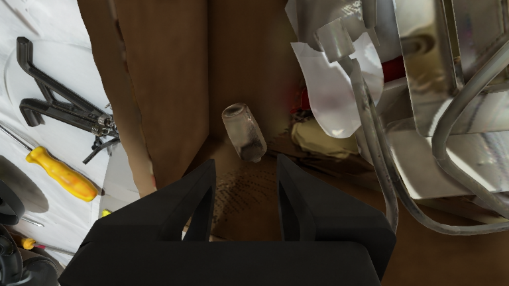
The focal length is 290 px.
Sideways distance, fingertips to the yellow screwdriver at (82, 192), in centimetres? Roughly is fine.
16 to the left

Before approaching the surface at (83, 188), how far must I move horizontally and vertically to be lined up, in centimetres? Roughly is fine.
16 to the left, then 10 down

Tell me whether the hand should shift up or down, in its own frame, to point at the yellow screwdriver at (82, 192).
down

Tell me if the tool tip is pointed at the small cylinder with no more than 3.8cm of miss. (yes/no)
yes

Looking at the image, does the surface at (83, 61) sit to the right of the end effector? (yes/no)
no

